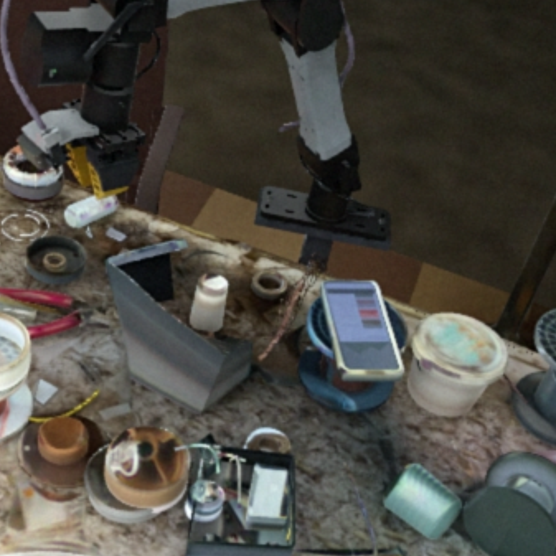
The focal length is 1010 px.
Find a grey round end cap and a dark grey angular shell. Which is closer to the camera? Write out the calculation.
Grey round end cap: at (56, 261), depth ≈ 137.4 cm
Dark grey angular shell: at (167, 367), depth ≈ 122.4 cm
Depths: 122.4 < 137.4
Closer to the camera: dark grey angular shell
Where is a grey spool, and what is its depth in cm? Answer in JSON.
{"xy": [520, 528], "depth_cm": 113.1}
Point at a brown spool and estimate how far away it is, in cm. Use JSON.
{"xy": [56, 467], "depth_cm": 114.5}
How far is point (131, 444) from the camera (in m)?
1.118
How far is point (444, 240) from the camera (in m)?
2.894
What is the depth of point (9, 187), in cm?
143.7
